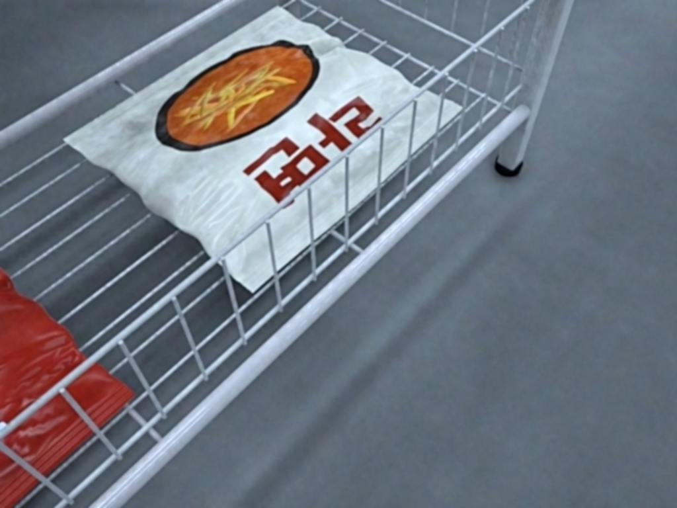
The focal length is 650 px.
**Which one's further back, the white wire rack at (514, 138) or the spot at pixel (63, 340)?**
The white wire rack at (514, 138)

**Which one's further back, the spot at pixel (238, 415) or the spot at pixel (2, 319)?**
The spot at pixel (238, 415)

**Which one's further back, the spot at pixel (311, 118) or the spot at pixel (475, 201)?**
The spot at pixel (475, 201)

